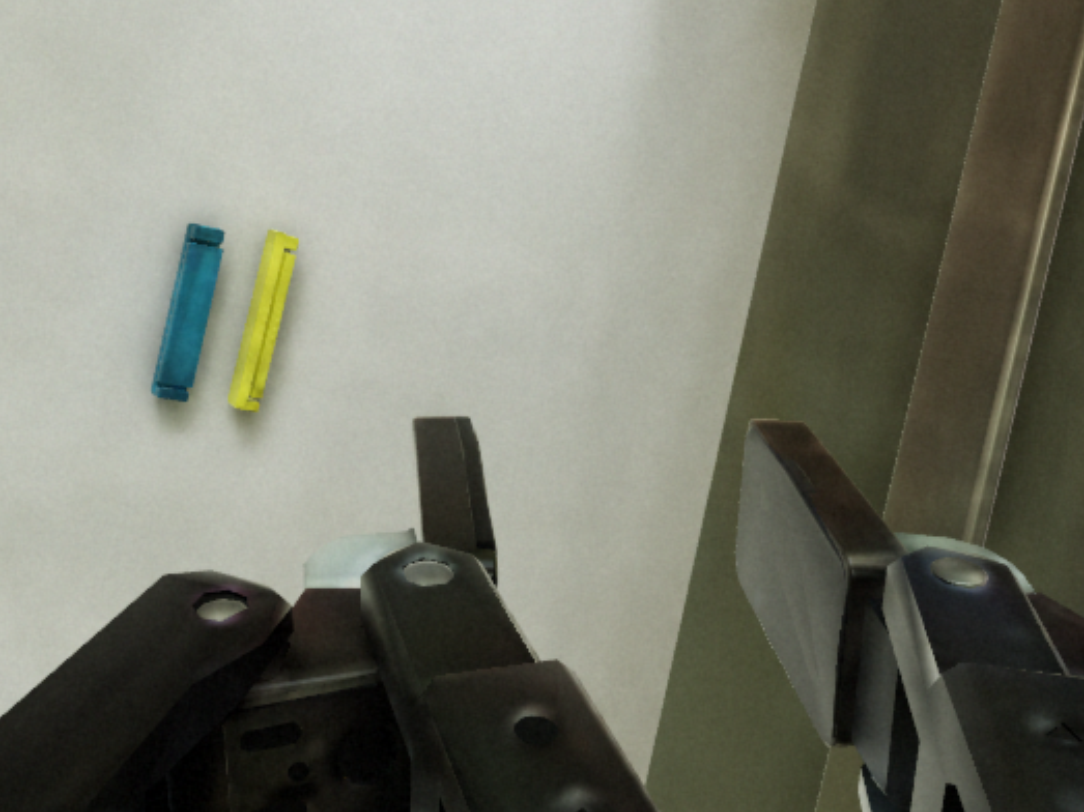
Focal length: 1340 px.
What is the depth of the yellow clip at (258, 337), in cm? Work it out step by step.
Physical size ≈ 6.5 cm
Edge pixels: (242, 409), (284, 232)
Size in the image = √((284 − 242)² + (409 − 232)²) = 182 px
Depth = focal length × physical size ÷ size in the image = 1340 × 6.5 ÷ 182 = 47.9 cm
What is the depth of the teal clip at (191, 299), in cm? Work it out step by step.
Physical size ≈ 6.2 cm
Edge pixels: (169, 399), (208, 225)
Size in the image = √((208 − 169)² + (399 − 225)²) = 178 px
Depth = focal length × physical size ÷ size in the image = 1340 × 6.2 ÷ 178 = 46.7 cm
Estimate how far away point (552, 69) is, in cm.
52.9
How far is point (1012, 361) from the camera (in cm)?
22.3
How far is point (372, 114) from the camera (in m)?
0.50
